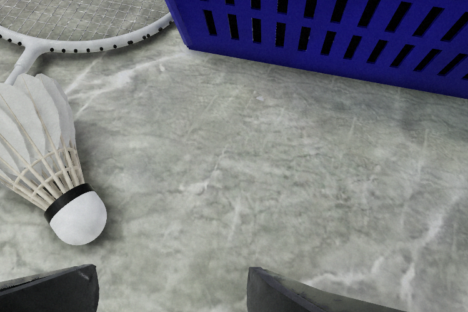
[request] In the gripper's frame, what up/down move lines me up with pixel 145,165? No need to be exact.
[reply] down: 5 cm
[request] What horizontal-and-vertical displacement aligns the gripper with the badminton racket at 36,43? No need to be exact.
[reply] left: 11 cm, up: 1 cm
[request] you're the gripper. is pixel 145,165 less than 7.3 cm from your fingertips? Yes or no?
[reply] no
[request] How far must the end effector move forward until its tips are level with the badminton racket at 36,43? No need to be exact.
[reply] 19 cm
